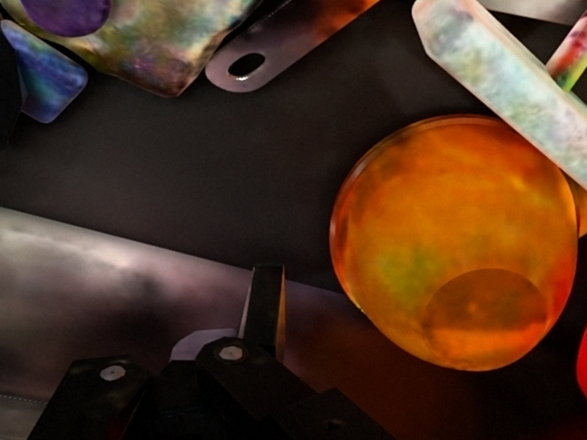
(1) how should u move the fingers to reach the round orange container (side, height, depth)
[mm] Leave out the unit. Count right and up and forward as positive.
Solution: [+9, +19, +17]
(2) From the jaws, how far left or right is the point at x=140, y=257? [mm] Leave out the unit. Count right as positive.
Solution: -81
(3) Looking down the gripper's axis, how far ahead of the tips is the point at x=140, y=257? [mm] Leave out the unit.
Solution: 39
